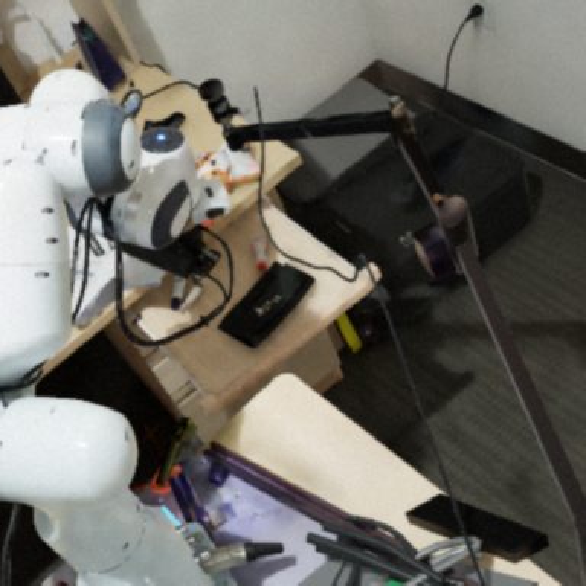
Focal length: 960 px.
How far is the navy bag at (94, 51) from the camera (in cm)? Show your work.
Real size: about 17.5 cm
Edges: (75, 22), (116, 85)
Apparent size = sqrt((116 - 75)^2 + (85 - 22)^2) = 75 px
Depth = focal length * real size / apparent size = 960 * 17.5 / 75 = 224.0 cm
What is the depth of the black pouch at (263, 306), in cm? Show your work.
Real size: about 16.6 cm
Edges: (235, 338), (298, 269)
Apparent size = sqrt((298 - 235)^2 + (338 - 269)^2) = 93 px
Depth = focal length * real size / apparent size = 960 * 16.6 / 93 = 171.4 cm
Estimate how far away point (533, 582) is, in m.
1.101
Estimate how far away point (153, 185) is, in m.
1.411
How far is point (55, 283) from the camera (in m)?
0.969
